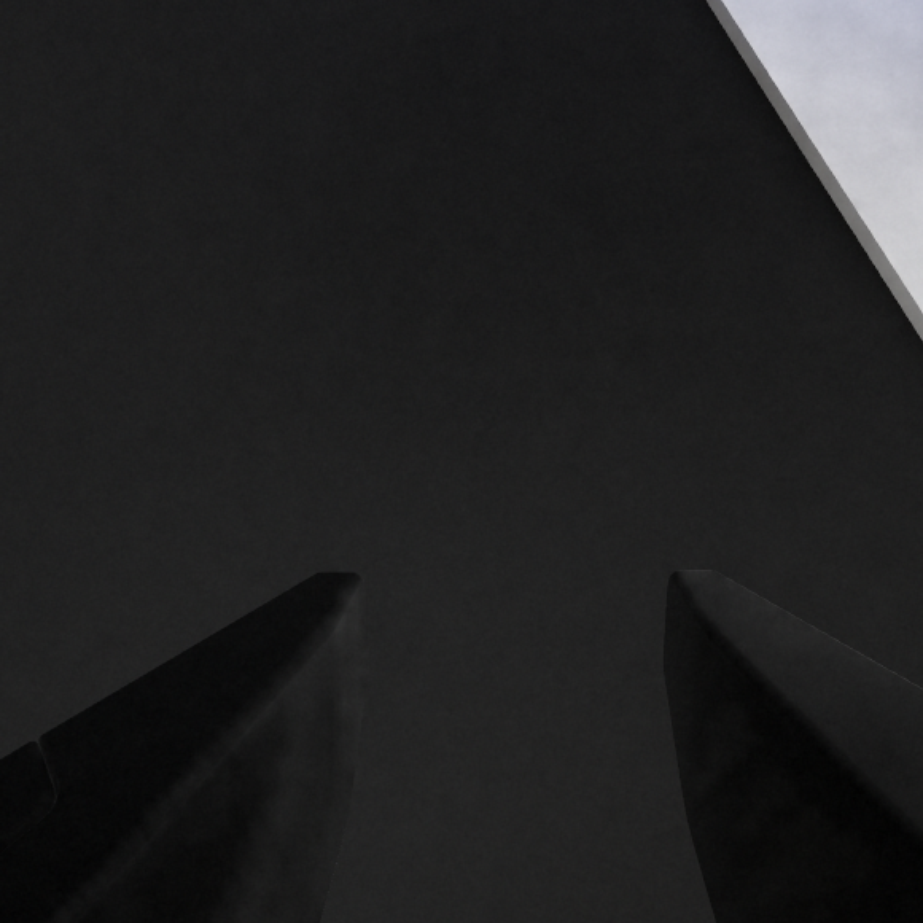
The separation between the fingertips and pixel column 91, row 473 measures 137 mm.
The separation between the fingertips and pixel column 31, row 603 measures 138 mm.
